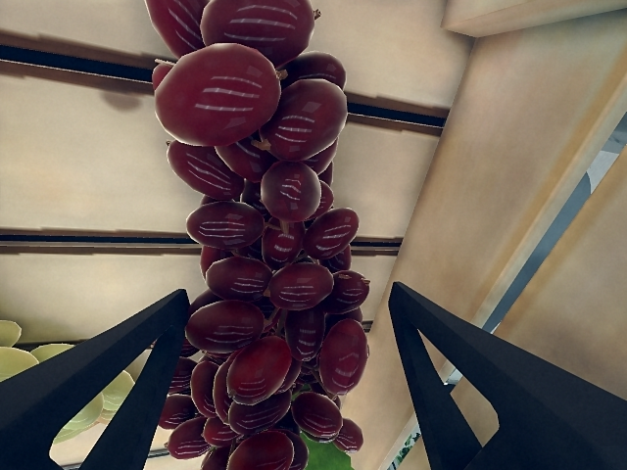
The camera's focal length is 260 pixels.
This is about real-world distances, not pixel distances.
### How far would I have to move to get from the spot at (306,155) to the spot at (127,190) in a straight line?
9.3 centimetres

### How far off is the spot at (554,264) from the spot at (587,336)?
2.1 centimetres

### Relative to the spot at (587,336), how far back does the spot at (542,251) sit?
13.4 centimetres

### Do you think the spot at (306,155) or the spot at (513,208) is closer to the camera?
The spot at (306,155)

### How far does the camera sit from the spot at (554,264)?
8.0 centimetres

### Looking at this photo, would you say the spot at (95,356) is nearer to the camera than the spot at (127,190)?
Yep

